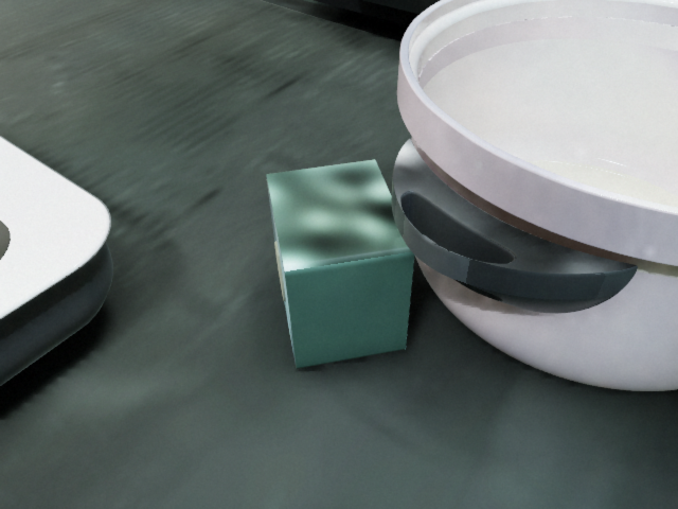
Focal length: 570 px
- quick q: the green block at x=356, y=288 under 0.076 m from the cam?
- no
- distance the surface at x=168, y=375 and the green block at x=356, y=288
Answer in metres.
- 0.057 m
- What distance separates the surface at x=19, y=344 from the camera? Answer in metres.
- 0.130 m
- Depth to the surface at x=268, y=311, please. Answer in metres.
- 0.165 m
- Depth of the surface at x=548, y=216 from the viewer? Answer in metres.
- 0.103 m
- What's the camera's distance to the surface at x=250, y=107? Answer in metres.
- 0.250 m
